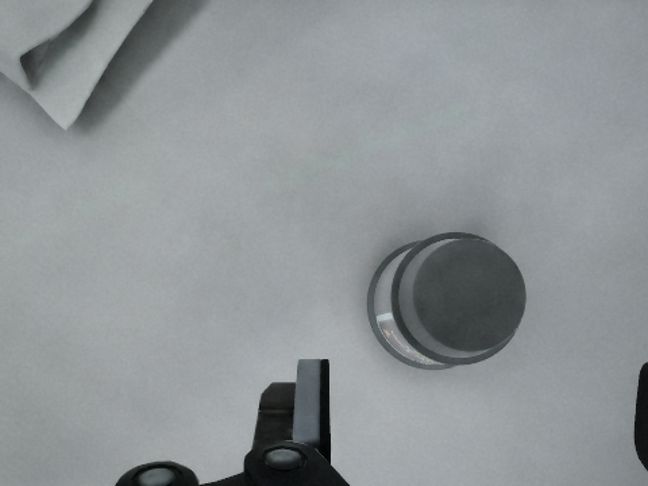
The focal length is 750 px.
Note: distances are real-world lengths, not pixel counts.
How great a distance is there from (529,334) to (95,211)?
159 mm

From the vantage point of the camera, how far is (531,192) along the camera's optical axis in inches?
10.46

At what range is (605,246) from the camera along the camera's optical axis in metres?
0.264

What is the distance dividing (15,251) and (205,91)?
89mm

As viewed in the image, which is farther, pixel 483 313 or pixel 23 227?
pixel 23 227

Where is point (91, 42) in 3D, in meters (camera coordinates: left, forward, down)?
(0.078, 0.249, -0.067)

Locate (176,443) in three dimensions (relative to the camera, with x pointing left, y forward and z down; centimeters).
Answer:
(5.1, 25.5, 6.9)

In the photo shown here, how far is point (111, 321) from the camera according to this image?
0.260m

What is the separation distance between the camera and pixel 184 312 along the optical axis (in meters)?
0.260

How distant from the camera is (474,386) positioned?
25.8 centimetres

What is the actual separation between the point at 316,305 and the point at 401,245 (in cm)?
3.7

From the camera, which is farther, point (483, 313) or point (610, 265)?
point (610, 265)

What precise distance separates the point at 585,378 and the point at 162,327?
0.481ft

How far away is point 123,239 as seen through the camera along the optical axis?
26.3 cm

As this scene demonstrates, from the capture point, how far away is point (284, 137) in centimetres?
26.8

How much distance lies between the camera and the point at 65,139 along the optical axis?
0.267 m
